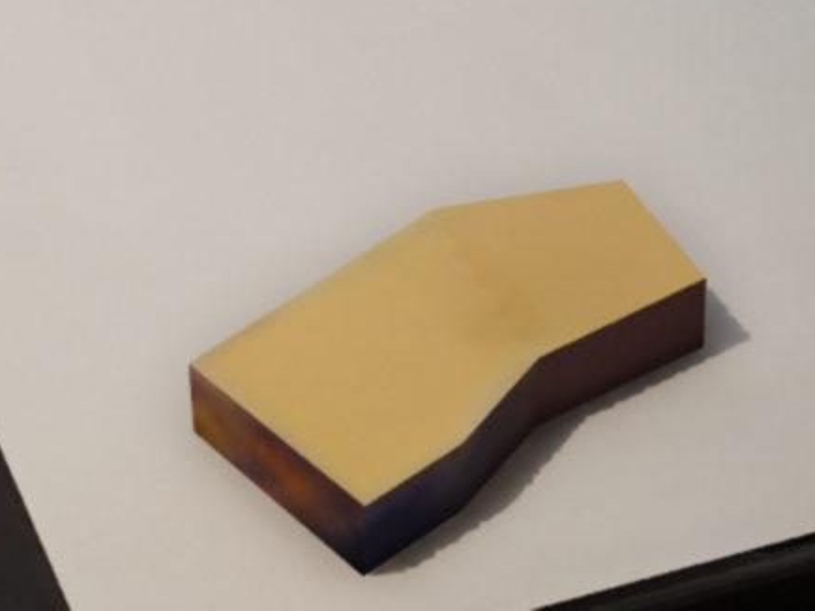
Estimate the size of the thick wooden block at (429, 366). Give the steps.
Actual size ≈ 6.3 cm
Edges: (255, 483), (654, 217)
Size in pixels = √((654 - 255)² + (483 - 217)²) = 480 px
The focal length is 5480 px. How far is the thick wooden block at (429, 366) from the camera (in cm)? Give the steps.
Depth = focal length × actual size / size in pixels = 5480 × 6.3 / 480 = 71.9 cm
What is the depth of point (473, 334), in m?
0.680
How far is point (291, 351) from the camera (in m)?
0.679
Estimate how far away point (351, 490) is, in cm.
66.2
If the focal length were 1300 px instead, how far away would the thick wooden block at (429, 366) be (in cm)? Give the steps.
Depth = focal length × actual size / size in pixels = 1300 × 6.3 / 480 = 17.1 cm
